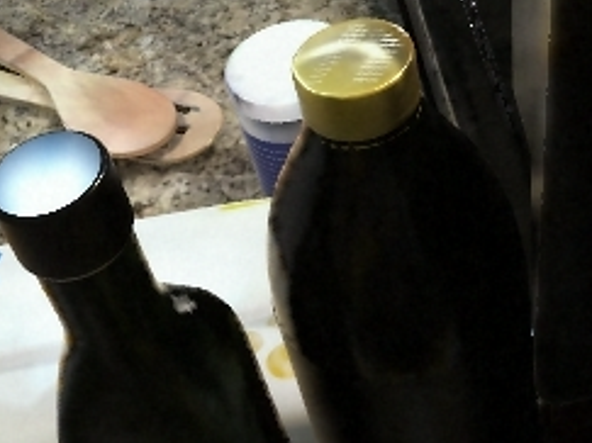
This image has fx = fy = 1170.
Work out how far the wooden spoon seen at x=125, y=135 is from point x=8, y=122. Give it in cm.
11

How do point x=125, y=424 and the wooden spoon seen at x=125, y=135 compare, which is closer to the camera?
point x=125, y=424

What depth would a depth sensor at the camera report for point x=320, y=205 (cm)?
33

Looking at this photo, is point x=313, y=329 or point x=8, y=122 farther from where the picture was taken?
point x=8, y=122

